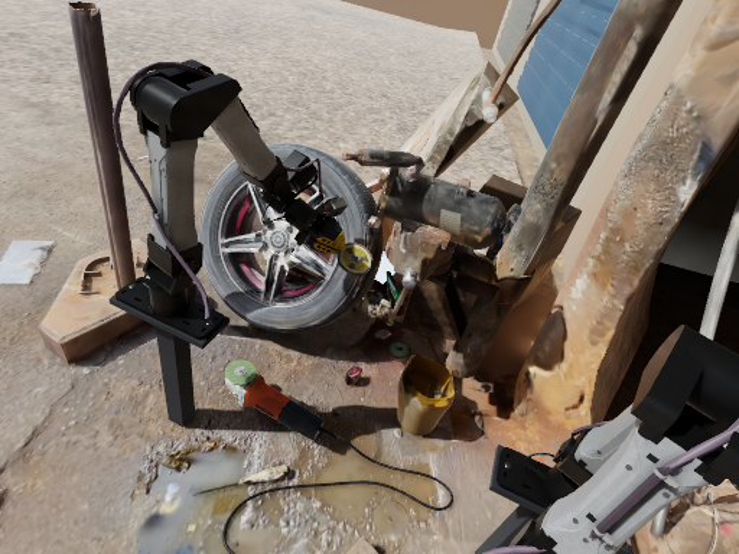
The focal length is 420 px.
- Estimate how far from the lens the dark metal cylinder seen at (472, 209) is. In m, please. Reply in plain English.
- About 0.811 meters.
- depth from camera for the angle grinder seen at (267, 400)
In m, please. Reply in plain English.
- I'd say 1.049 meters.
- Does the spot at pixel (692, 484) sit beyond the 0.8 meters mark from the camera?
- no
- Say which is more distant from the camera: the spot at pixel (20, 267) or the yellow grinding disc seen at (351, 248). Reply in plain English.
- I'd go with the spot at pixel (20, 267).
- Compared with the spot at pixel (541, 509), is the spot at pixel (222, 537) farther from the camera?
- yes
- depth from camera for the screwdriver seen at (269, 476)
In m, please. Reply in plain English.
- Close to 0.946 meters.
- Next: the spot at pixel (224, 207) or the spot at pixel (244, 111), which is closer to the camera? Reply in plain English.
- The closer one is the spot at pixel (244, 111).
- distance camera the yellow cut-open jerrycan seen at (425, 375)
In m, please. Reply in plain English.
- 1.155 meters.
